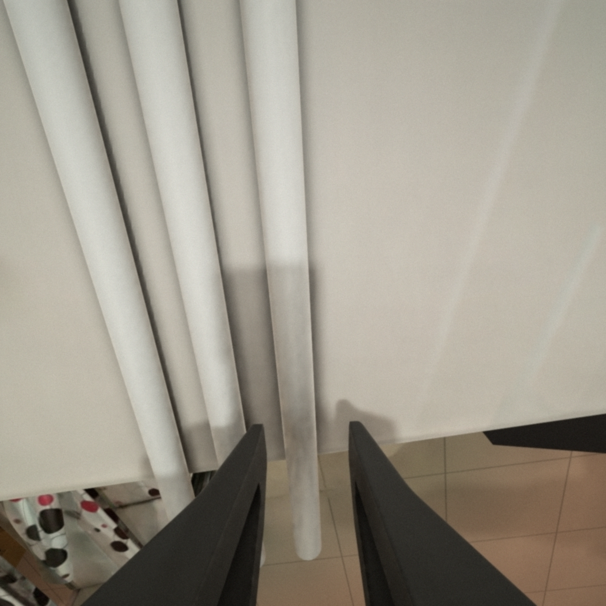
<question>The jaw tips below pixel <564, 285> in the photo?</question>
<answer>yes</answer>
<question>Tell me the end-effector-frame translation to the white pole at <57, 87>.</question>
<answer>left 5.0 cm / up 8.7 cm / forward 0.9 cm</answer>
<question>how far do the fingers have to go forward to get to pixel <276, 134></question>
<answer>roughly 0.9 cm</answer>
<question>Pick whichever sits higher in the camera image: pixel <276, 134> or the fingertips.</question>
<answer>pixel <276, 134></answer>
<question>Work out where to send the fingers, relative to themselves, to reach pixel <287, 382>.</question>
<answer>left 0.6 cm / up 1.2 cm / forward 1.0 cm</answer>
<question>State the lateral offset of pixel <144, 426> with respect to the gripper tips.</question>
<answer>left 5.0 cm</answer>
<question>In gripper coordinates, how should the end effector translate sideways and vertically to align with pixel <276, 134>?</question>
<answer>left 0.7 cm / up 7.8 cm</answer>
